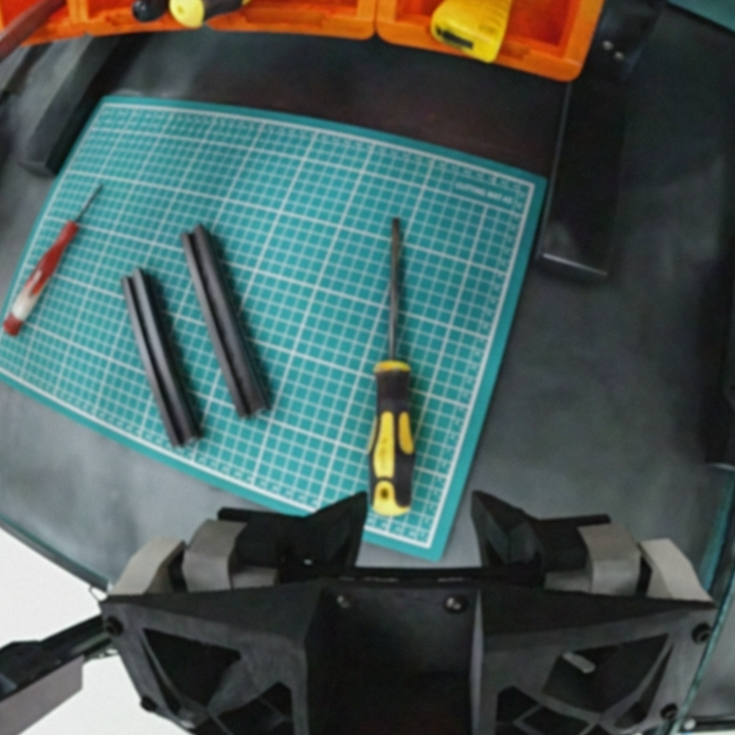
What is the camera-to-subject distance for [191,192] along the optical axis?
37.1 centimetres

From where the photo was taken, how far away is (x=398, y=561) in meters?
0.317

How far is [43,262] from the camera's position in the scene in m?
0.361

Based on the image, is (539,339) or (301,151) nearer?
(539,339)

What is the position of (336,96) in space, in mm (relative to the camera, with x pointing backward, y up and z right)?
(-374, 233, -33)

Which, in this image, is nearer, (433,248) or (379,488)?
(379,488)

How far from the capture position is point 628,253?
0.329 metres

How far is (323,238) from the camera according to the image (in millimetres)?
352

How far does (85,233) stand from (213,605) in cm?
40.3

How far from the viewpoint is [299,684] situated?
7.3 cm

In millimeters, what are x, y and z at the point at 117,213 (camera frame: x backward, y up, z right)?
(-377, 134, -225)

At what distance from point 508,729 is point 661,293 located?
335mm

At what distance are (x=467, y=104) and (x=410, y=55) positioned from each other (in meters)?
0.078

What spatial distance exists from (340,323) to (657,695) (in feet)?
0.964

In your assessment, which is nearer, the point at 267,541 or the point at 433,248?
the point at 267,541

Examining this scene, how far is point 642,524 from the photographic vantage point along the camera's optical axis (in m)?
0.300

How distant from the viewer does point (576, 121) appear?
0.323 m
